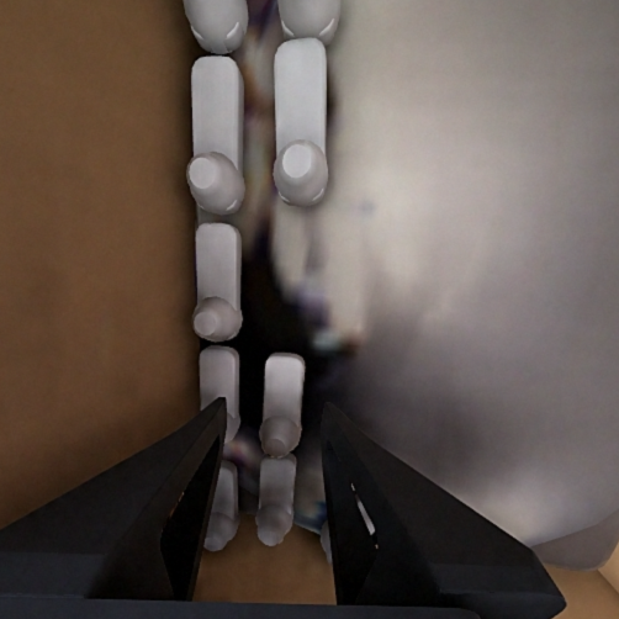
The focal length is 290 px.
**Question:** Find the depth of the small white knobbed bar located at (282, 430).
(A) 16.2 centimeters
(B) 11.5 centimeters
(C) 22.9 centimeters
**Answer:** B

**Question:** From this vantage point, how far off is the spot at pixel (601, 412)?
(A) 8.1 centimeters
(B) 5.3 centimeters
(C) 12.3 centimeters
(D) 18.7 centimeters
**Answer:** C

**Question:** Could you check if the spot at pixel (529, 347) is closer to the camera than 20 centimeters?
(A) Yes
(B) No
**Answer:** A

**Question:** Depth ordering question: the spot at pixel (358, 442) in front of the spot at pixel (244, 345) relative to the camera?
(A) Yes
(B) No
**Answer:** A

**Question:** If I'm looking through this camera, how far away is the spot at pixel (132, 31)?
(A) 3.1 centimeters
(B) 9.4 centimeters
(C) 16.4 centimeters
(D) 5.4 centimeters
**Answer:** B

**Question:** what is distance of the spot at pixel (74, 602) to the camera
**Answer:** 2.6 centimeters

**Question:** Based on this photo, what's the distance between the spot at pixel (244, 345) and the small white knobbed bar located at (282, 430)?
(A) 4.2 centimeters
(B) 2.6 centimeters
**Answer:** A

**Question:** Need depth of the spot at pixel (614, 466) from the camera.
(A) 12.5 centimeters
(B) 18.3 centimeters
**Answer:** A

